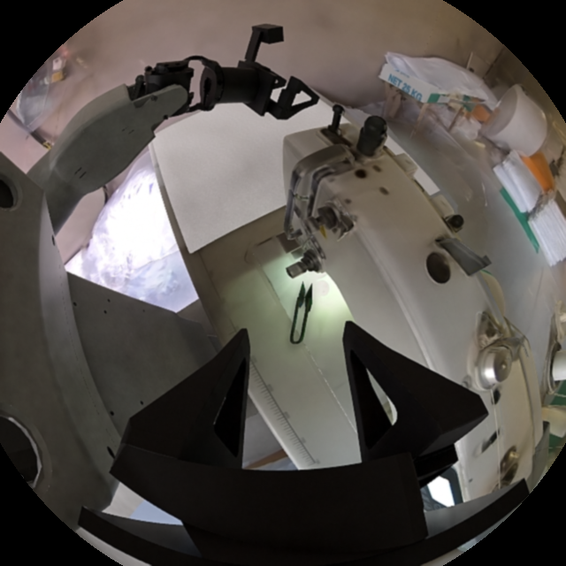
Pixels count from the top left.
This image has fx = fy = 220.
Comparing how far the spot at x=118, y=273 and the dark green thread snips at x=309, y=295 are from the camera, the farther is the spot at x=118, y=273.
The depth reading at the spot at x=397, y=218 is 5 inches.
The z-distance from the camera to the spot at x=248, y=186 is 16 inches.
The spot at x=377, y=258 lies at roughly 5 inches from the camera.
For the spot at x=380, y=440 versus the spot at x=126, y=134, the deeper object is the spot at x=126, y=134.
